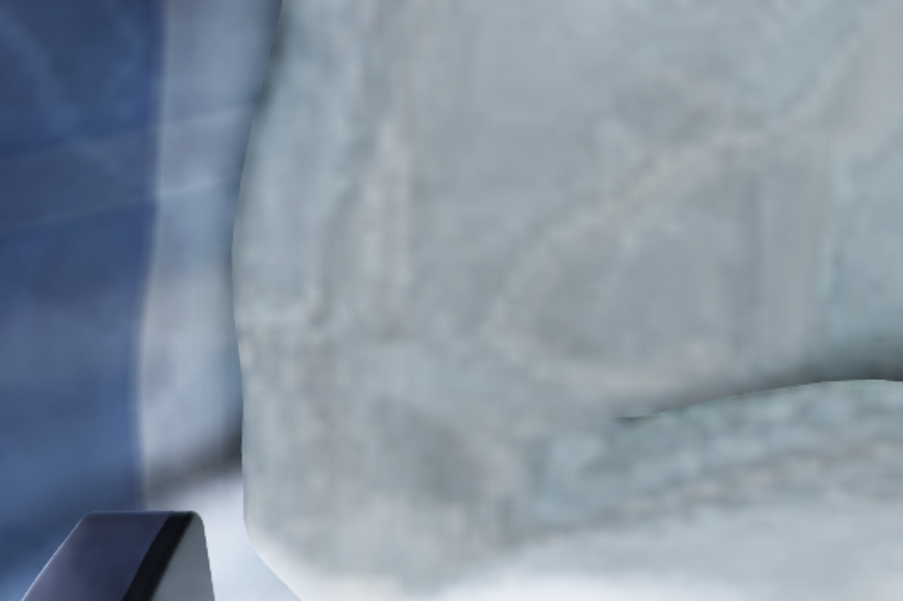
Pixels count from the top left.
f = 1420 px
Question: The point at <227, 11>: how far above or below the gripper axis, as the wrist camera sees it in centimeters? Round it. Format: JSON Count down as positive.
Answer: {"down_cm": -4}

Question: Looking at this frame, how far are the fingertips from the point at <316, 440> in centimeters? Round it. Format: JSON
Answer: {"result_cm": 4}

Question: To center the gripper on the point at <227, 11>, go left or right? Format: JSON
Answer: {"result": "left"}

